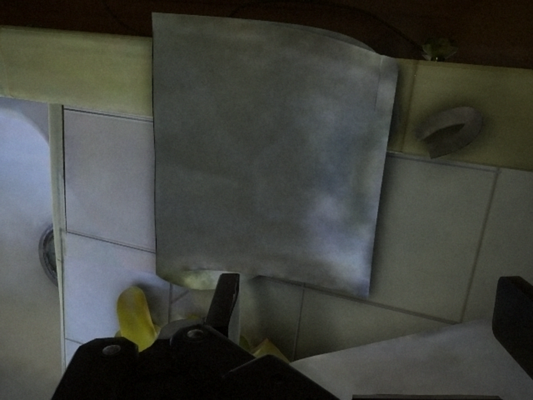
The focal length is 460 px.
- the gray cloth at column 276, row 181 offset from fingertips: 3 centimeters left, 1 centimeter up, 15 centimeters forward
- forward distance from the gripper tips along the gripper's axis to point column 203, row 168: 16 centimeters
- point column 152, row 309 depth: 39 centimeters
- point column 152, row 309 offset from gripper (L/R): 13 centimeters left
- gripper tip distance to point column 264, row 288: 19 centimeters
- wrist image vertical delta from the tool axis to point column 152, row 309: 12 centimeters down
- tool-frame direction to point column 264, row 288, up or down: down
